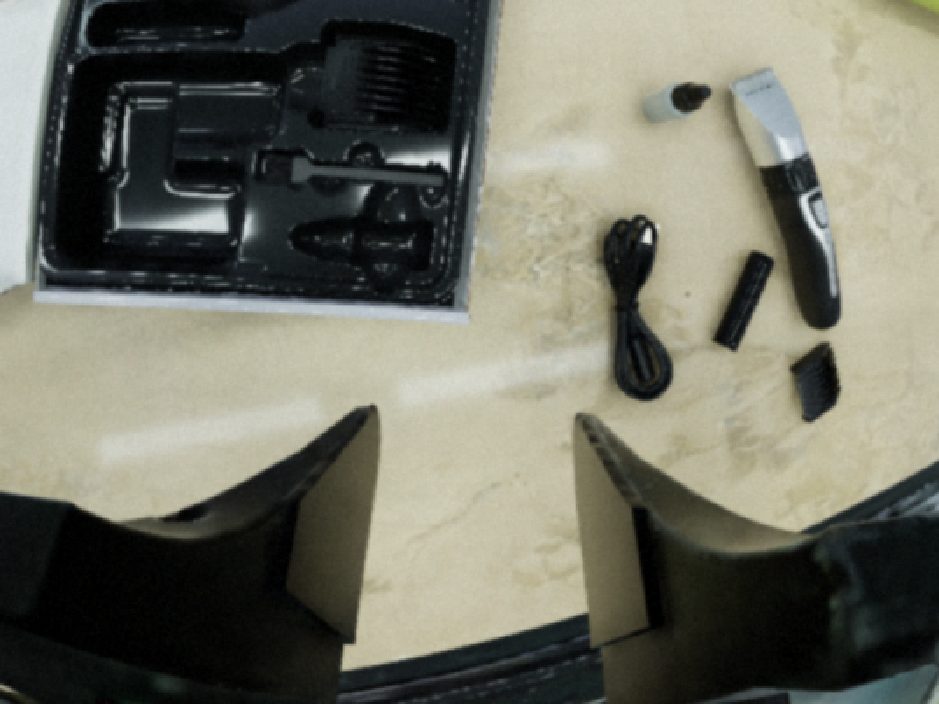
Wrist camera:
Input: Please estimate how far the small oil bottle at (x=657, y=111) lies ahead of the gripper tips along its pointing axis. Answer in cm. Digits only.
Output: 21
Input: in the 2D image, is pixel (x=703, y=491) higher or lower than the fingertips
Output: lower
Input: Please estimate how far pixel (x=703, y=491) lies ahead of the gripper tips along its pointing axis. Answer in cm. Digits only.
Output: 8
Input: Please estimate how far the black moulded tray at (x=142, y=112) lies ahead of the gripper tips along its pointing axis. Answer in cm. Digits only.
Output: 16
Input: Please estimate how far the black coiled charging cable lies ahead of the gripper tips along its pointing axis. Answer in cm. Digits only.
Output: 15
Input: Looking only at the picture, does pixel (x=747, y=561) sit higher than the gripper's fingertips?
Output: no
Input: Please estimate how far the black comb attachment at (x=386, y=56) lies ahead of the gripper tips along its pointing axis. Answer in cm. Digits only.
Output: 16
